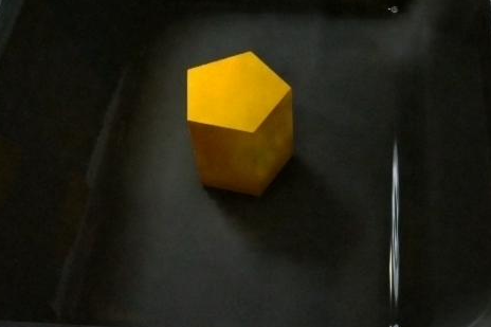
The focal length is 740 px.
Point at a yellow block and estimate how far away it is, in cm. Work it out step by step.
Location: (253, 134)
Edges: (240, 54), (240, 192)
Size in pixels = 192 - 54 = 138 px
True size ≈ 5.2 cm
Distance = focal length · true size / size in pixels = 740 · 5.2 / 138 = 27.9 cm
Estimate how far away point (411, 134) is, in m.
0.298
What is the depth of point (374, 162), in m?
0.296
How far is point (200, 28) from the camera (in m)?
0.341
